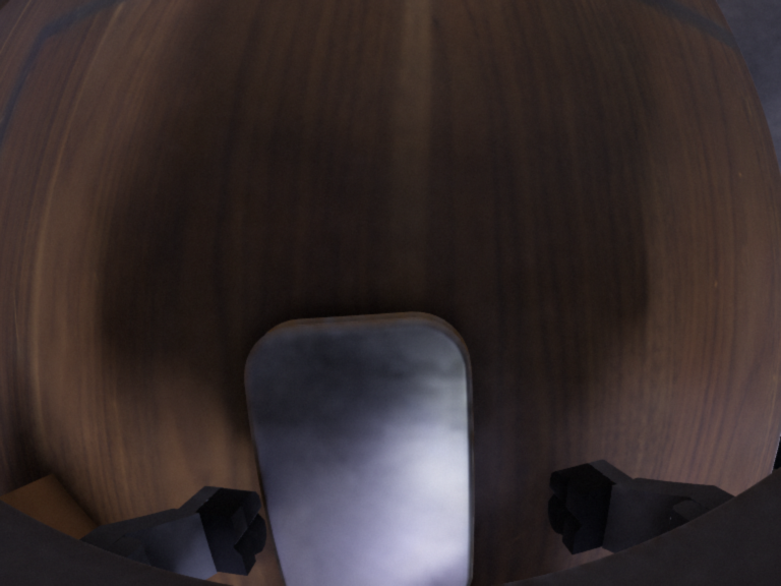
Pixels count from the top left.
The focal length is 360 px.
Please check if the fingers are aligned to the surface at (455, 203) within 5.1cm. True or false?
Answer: false
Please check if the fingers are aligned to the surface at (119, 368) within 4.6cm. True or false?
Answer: false
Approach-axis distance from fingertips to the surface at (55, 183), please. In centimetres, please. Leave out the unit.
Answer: 2.7
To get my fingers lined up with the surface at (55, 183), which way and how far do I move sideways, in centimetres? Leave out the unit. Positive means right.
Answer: -16.5
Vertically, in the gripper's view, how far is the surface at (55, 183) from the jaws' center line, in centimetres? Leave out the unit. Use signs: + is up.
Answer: +11.0
